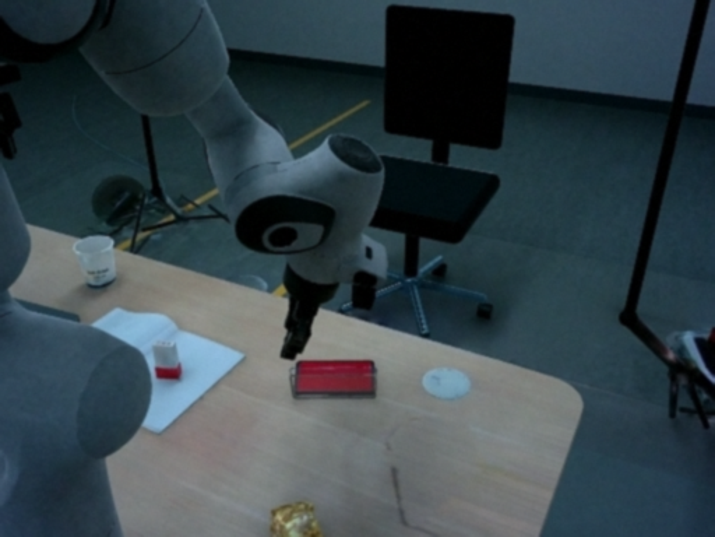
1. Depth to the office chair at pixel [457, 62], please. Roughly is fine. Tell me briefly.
2.3 meters from the camera.
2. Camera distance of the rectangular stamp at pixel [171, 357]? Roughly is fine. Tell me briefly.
Depth: 1.1 meters.
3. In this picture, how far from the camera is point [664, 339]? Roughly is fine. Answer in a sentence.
The depth is 2.4 meters.
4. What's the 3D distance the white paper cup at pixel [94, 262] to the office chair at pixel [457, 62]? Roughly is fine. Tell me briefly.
About 1.4 meters.
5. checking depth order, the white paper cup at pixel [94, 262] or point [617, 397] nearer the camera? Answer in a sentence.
The white paper cup at pixel [94, 262] sits closer.
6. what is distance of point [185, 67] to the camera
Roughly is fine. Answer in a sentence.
That's 0.6 meters.
